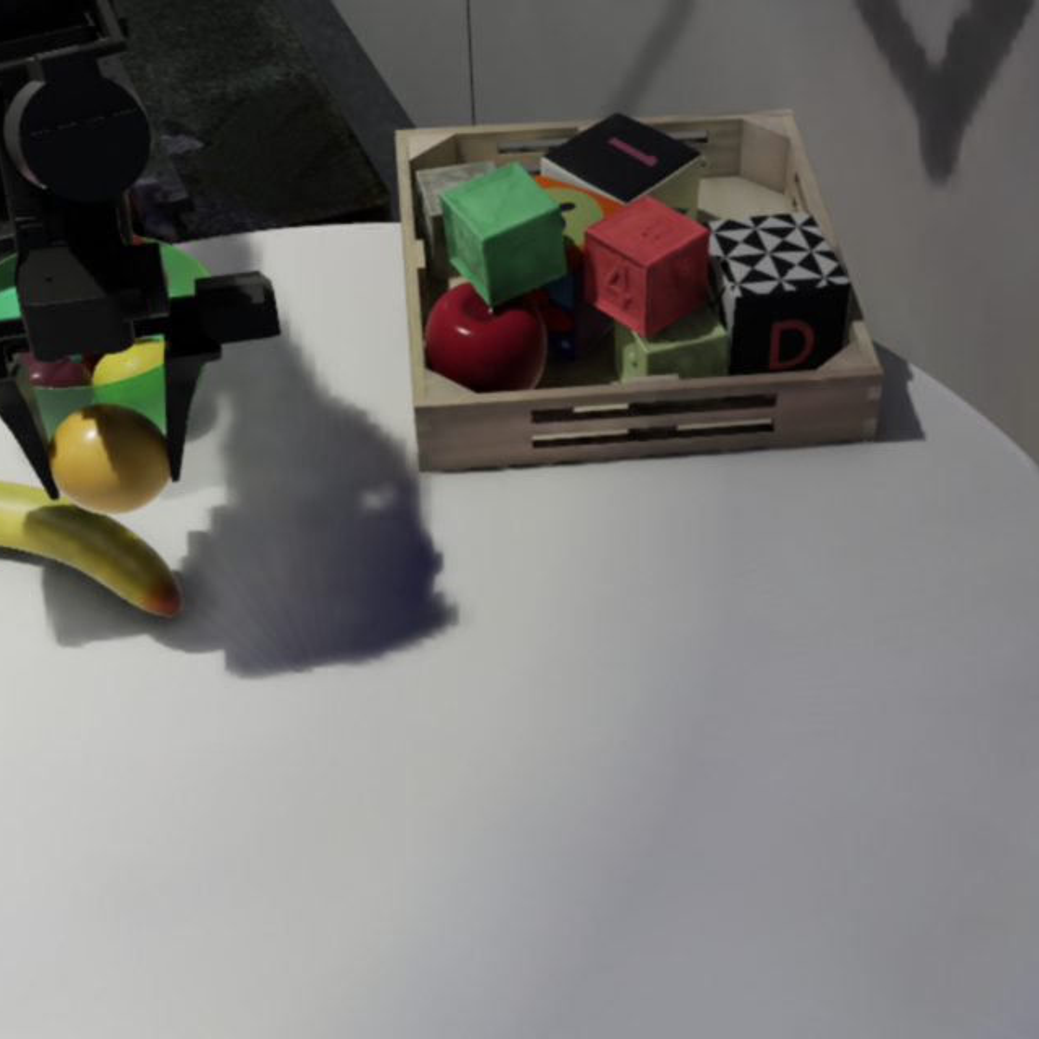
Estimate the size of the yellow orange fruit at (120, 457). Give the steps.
True span ≈ 5.8 cm
Edge pixels: (50, 465), (167, 452)
Span in the image = √((167 − 50)² + (465 − 452)²) = 118 px
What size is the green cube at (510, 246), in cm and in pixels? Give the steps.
True span ≈ 7.4 cm
Edge pixels: (480, 176), (529, 290)
Span in the image = √((529 − 480)² + (290 − 176)²) = 124 px
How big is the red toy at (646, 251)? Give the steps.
True span ≈ 9.1 cm
Edge pixels: (646, 194), (646, 337)
Span in the image = 337 − 194 = 143 px
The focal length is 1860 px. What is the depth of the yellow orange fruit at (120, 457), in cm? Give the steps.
Depth = focal length × true span ÷ span in the image = 1860 × 5.8 ÷ 118 = 91.4 cm
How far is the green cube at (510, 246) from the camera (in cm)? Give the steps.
Depth = focal length × true span ÷ span in the image = 1860 × 7.4 ÷ 124 = 111.0 cm
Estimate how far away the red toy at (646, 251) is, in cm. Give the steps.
Depth = focal length × true span ÷ span in the image = 1860 × 9.1 ÷ 143 = 118.4 cm
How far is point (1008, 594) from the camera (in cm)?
105.9
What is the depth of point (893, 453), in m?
1.143
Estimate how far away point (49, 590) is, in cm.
104.2
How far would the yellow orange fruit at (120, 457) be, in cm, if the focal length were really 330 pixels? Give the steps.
Depth = focal length × true span ÷ span in the image = 330 × 5.8 ÷ 118 = 16.2 cm
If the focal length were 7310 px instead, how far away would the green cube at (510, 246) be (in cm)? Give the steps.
Depth = focal length × true span ÷ span in the image = 7310 × 7.4 ÷ 124 = 436.2 cm
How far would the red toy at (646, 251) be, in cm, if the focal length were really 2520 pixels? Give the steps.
Depth = focal length × true span ÷ span in the image = 2520 × 9.1 ÷ 143 = 160.4 cm
